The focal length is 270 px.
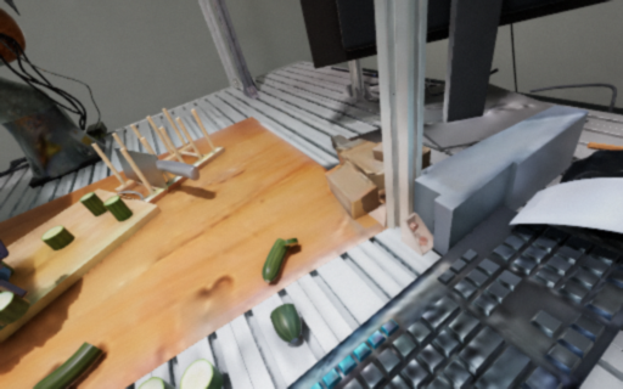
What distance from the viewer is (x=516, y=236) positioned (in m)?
0.30

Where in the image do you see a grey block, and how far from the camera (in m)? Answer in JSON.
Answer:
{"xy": [514, 179], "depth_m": 0.314}

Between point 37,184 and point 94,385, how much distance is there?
0.76 metres

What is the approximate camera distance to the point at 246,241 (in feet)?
1.35

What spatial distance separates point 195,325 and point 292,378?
134mm

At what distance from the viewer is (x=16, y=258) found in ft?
1.57

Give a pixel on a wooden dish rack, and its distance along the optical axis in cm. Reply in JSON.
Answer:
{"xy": [200, 163], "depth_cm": 62.3}

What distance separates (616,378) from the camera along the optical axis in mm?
220

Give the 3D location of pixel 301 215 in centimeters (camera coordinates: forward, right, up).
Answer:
(42.9, -1.6, -3.3)

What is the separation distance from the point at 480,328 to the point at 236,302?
0.26 m

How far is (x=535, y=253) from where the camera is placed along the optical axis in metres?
0.28

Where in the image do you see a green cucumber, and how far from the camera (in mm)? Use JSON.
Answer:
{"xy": [89, 356], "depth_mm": 298}

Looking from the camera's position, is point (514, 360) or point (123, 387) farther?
point (123, 387)

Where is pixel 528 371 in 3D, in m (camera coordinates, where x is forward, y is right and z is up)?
(0.210, 0.166, -0.135)

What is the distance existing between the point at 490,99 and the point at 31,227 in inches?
40.03

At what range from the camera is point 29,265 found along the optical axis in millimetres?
454

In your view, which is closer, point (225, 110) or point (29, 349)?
point (29, 349)

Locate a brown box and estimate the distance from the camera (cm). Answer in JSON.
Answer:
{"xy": [353, 196], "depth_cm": 38.2}

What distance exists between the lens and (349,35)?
0.48 m

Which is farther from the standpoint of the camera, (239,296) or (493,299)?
(239,296)

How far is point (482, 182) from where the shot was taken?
29.1cm
